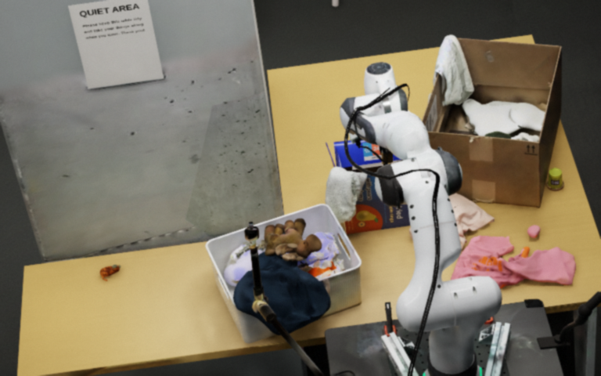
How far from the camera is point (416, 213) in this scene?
146.33 inches

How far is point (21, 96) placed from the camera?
4.26 metres

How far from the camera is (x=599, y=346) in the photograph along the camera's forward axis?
5.19 meters

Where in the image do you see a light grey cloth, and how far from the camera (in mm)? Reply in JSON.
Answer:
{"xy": [344, 186], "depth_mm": 4461}

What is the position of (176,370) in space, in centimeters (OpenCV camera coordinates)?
(-40.6, 59.6, 505.8)

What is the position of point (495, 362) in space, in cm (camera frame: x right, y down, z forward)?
(51.0, 45.5, 403.9)

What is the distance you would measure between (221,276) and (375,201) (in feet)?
1.77

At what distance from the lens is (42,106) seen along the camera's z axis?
4.29 m

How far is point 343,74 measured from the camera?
5.21 m

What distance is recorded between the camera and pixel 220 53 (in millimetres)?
4229

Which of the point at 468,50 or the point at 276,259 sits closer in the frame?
the point at 276,259

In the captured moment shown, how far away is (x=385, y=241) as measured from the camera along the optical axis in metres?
4.59

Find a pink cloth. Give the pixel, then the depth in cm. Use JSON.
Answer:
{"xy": [476, 251], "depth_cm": 451.3}

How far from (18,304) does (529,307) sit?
2167mm

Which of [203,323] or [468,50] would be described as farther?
[468,50]

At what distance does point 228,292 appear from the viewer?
13.998ft

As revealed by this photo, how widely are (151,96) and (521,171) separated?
111.1 cm

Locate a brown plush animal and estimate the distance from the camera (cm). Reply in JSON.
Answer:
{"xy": [302, 251], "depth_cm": 428.3}

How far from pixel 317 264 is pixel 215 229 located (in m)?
0.45

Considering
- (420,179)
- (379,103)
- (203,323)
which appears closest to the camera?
(420,179)
